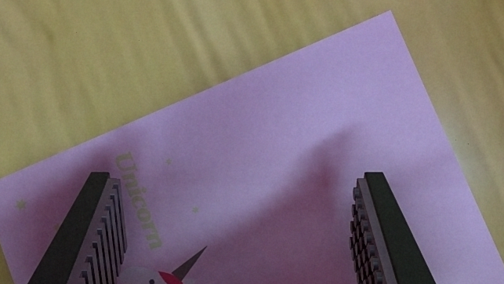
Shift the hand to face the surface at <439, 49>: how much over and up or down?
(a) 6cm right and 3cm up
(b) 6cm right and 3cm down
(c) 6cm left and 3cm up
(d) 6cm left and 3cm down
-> a
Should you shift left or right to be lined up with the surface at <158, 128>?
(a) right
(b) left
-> b
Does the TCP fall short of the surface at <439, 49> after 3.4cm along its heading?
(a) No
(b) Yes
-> b
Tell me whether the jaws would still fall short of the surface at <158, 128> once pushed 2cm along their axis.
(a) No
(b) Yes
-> b
